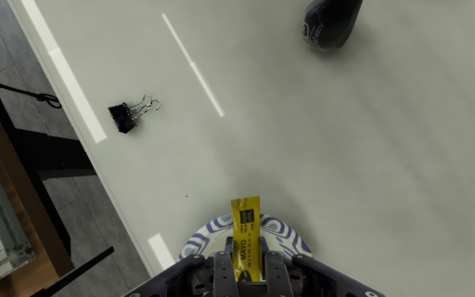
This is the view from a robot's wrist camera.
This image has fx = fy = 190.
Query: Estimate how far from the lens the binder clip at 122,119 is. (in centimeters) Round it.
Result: 23
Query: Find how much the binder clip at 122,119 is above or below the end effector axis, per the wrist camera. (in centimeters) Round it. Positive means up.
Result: +14
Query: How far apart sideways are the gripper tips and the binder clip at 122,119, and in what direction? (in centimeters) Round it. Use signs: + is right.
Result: -15
